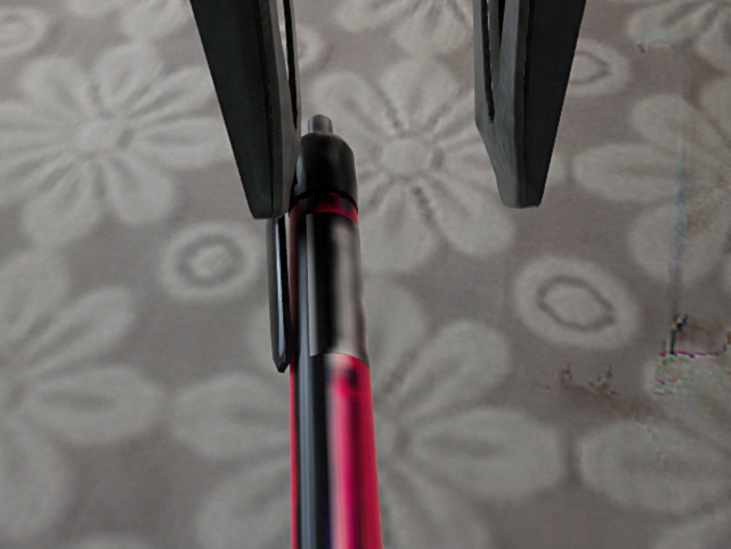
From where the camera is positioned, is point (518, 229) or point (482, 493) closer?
point (482, 493)

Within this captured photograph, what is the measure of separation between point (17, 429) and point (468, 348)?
117 mm

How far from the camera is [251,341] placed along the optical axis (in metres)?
0.239

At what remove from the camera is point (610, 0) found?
0.325 metres

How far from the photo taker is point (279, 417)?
224 millimetres

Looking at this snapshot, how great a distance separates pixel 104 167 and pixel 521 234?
13.2 centimetres

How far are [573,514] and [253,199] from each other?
5.01 inches

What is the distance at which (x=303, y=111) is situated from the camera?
295 millimetres

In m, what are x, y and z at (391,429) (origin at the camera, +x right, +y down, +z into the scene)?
(0.007, 0.038, 0.221)

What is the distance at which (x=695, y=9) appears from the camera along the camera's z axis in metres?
0.320

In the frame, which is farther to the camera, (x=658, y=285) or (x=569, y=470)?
(x=658, y=285)

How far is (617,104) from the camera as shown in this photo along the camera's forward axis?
0.955 ft

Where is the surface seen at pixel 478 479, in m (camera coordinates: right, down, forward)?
(0.027, 0.049, 0.212)

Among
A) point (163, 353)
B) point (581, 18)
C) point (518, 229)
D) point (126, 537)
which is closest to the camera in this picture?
point (581, 18)

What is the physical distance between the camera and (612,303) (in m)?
0.242

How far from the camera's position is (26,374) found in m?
0.234
